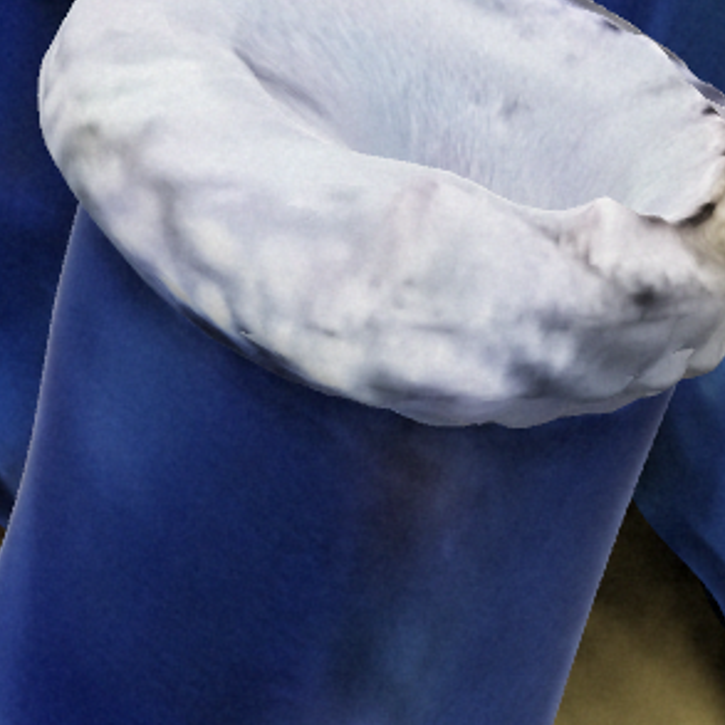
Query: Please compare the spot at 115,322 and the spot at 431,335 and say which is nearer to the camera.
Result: spot at 431,335
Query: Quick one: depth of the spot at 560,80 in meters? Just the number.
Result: 0.214
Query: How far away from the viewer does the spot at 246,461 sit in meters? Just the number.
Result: 0.183
